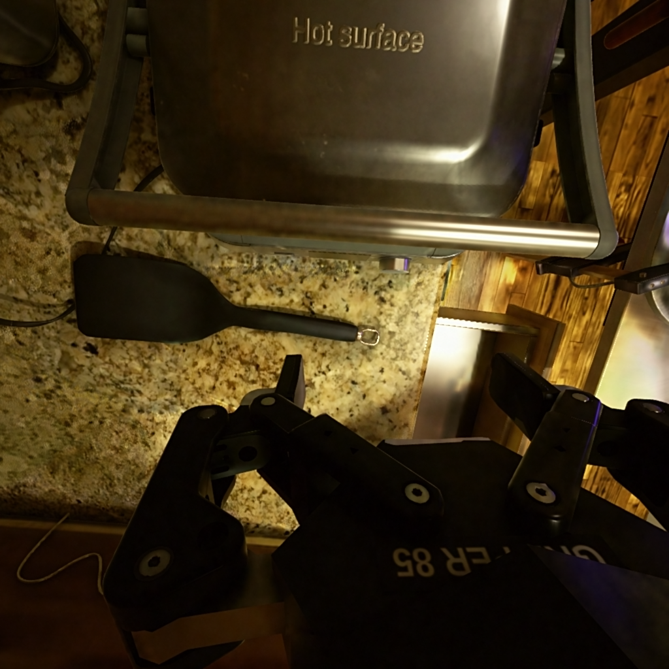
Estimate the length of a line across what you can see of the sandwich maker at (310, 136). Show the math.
True span ≈ 32.4 cm
Edges: (83, 136), (598, 136)
Apparent span = 598 - 83 = 515 px
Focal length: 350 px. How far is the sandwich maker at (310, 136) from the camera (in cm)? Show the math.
Depth = focal length × true span / apparent span = 350 × 32.4 / 515 = 22.0 cm
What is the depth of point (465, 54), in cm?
22.4
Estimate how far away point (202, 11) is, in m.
0.216
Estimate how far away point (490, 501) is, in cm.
7.8
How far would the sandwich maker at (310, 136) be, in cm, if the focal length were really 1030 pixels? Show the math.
Depth = focal length × true span / apparent span = 1030 × 32.4 / 515 = 64.8 cm
